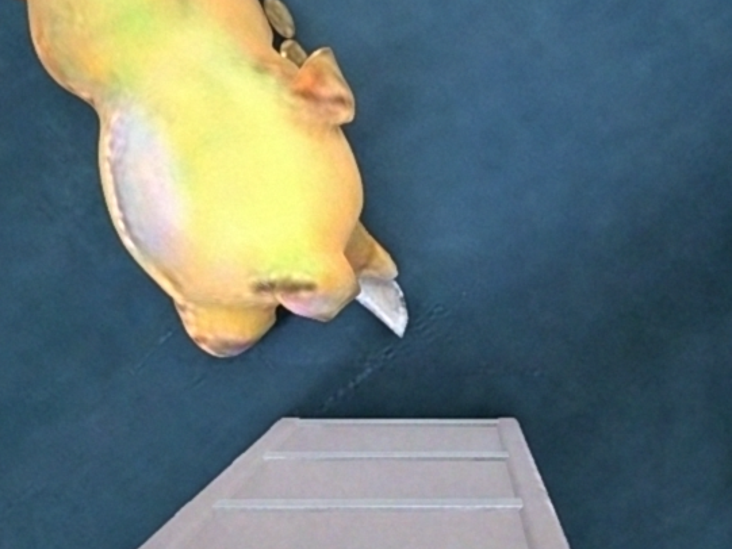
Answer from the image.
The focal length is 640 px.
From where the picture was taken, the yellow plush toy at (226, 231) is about 28.7 centimeters away.
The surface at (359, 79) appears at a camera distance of 36.0 centimeters.
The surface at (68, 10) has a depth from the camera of 29.0 centimeters.
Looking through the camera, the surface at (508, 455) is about 28.4 centimeters away.
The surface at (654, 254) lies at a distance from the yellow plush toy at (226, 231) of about 22.5 centimeters.
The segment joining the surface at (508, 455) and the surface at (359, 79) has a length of 21.2 centimeters.
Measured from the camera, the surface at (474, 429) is 33.9 centimeters away.
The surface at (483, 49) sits 35.2 centimeters from the camera.
